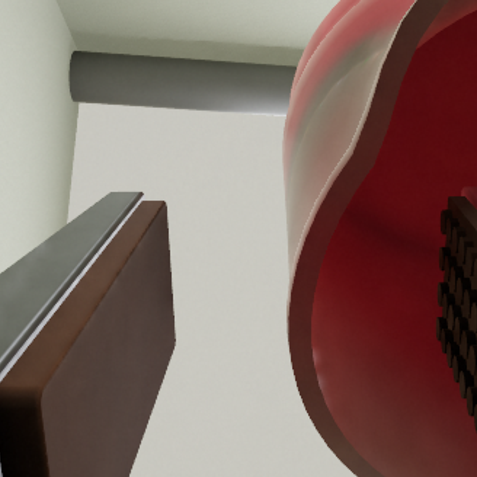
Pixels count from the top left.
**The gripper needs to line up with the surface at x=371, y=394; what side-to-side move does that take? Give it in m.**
0.012 m to the right, approximately.

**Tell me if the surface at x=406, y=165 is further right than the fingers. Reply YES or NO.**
YES

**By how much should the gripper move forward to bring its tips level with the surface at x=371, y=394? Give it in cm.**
2.5 cm along the approach axis.

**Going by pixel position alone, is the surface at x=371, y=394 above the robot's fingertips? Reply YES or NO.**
NO.

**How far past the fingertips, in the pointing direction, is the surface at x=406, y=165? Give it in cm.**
The surface at x=406, y=165: 7.4 cm.

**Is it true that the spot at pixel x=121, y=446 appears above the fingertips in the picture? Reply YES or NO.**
NO.

